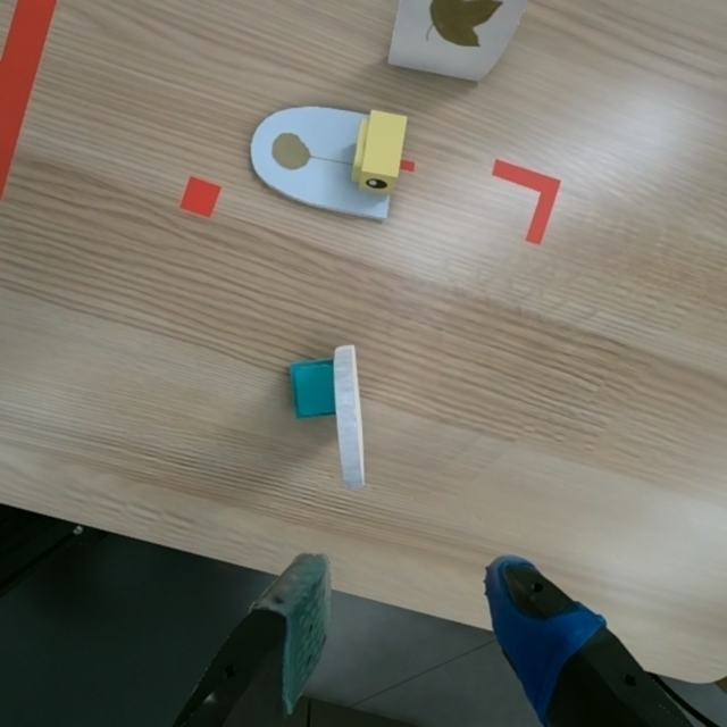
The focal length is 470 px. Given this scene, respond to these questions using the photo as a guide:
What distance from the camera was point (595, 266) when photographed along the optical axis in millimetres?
297

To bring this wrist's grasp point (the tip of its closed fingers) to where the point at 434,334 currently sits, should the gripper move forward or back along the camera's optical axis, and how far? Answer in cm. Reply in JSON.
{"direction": "forward", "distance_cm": 16.6}

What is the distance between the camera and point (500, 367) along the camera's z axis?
296 millimetres

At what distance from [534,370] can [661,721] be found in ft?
0.778

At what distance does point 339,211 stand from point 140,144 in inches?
4.76

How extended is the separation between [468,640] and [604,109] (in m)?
1.136

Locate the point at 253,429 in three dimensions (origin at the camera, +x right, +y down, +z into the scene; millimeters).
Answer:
(-67, 41, 288)

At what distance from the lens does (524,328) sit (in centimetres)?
29.6

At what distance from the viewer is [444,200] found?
0.288 metres

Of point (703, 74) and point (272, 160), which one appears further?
point (703, 74)

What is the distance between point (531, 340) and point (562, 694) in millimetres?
228

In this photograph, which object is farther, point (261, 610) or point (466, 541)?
point (466, 541)

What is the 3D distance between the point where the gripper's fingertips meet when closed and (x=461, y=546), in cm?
19.5

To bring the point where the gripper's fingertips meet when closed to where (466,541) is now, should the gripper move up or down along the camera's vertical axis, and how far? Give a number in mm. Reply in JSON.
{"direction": "down", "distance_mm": 65}

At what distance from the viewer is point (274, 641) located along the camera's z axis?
0.089 metres

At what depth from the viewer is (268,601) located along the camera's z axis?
0.095 meters

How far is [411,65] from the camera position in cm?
27.9

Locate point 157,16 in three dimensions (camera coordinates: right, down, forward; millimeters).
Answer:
(-118, -199, 271)

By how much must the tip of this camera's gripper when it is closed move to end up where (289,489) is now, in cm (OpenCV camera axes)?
(-5.8, 2.9, 16.5)

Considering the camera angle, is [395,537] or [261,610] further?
[395,537]

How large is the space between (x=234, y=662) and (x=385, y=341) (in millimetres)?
219

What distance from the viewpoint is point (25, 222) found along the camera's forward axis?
10.71 inches

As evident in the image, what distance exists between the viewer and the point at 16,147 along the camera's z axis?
26.9 cm

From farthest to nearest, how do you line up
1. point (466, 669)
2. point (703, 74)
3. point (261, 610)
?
point (466, 669) → point (703, 74) → point (261, 610)

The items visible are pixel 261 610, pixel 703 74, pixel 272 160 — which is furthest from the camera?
pixel 703 74

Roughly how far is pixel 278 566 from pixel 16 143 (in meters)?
0.291

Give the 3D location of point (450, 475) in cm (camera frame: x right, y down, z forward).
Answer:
(5.5, 7.1, 29.8)
